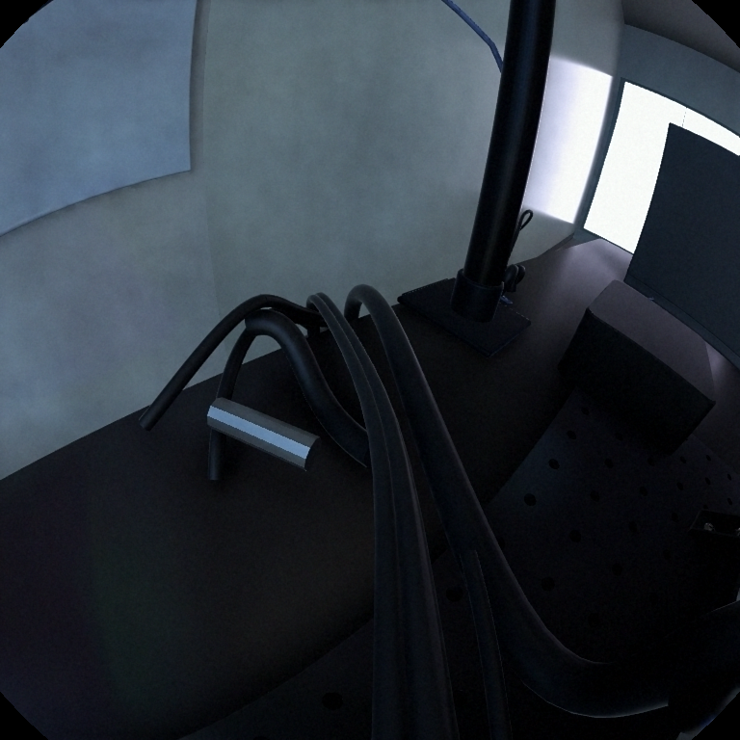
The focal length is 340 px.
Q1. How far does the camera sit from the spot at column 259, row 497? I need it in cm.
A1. 12.0cm

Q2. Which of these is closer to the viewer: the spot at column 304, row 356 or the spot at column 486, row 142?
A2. the spot at column 304, row 356

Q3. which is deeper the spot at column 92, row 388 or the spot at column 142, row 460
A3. the spot at column 92, row 388

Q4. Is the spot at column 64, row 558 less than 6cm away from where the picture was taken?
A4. no

